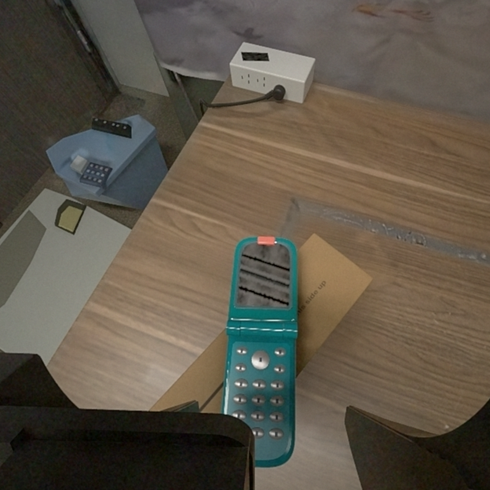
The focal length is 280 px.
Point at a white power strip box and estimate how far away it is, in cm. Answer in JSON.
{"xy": [295, 80], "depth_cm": 48.4}
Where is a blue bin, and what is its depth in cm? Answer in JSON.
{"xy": [148, 165], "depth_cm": 125.0}
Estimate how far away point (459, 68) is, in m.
0.450
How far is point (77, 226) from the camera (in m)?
1.199
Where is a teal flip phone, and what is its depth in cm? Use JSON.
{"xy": [256, 276], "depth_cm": 21.8}
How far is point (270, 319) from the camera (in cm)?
20.5
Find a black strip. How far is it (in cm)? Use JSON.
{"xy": [120, 129], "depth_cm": 113.8}
